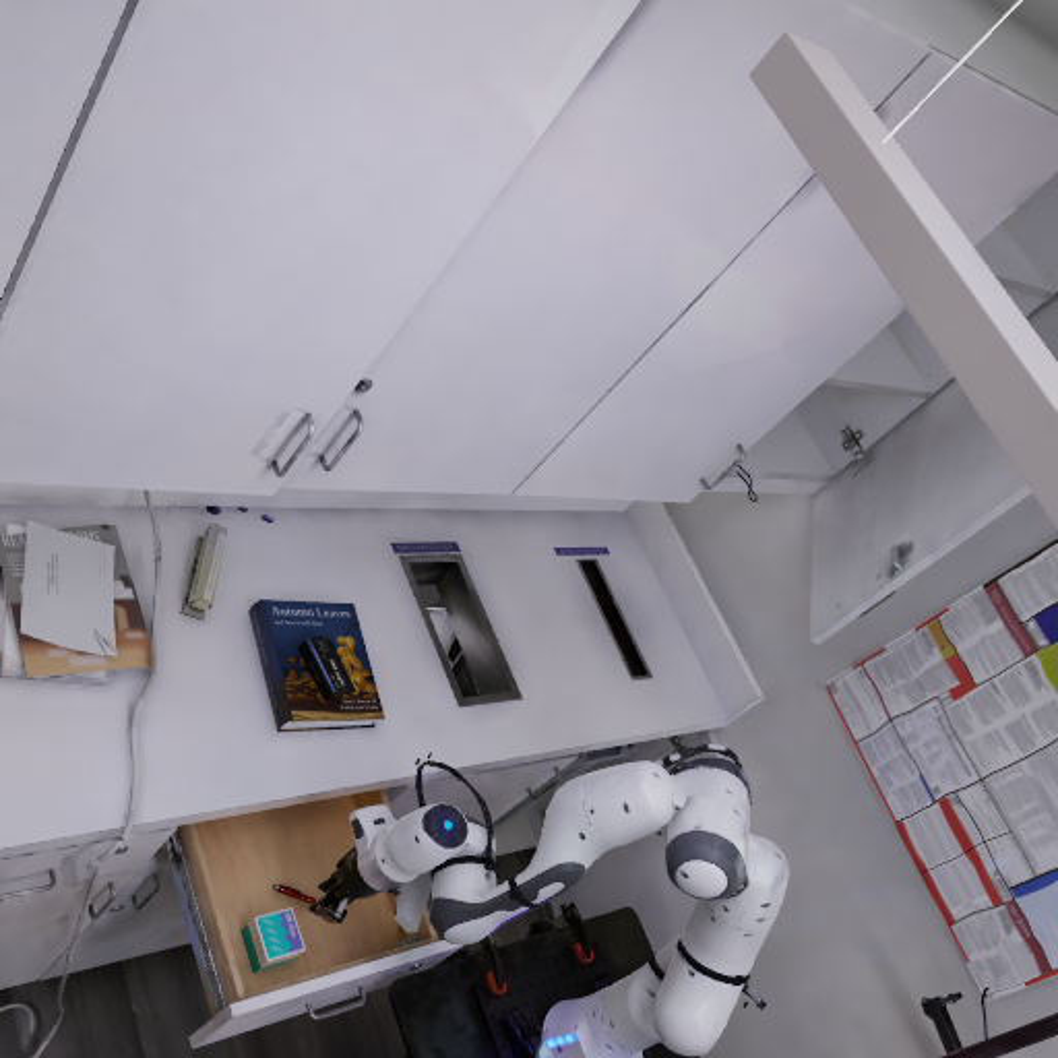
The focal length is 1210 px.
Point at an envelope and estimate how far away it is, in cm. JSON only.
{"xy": [83, 589], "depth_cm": 194.7}
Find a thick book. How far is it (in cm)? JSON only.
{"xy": [298, 697], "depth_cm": 205.0}
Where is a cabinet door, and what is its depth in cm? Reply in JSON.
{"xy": [831, 304], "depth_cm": 184.6}
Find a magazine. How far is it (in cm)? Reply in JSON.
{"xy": [69, 660], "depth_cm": 186.3}
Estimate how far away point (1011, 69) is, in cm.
167.0
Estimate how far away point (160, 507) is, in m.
2.170
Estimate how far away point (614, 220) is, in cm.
146.8
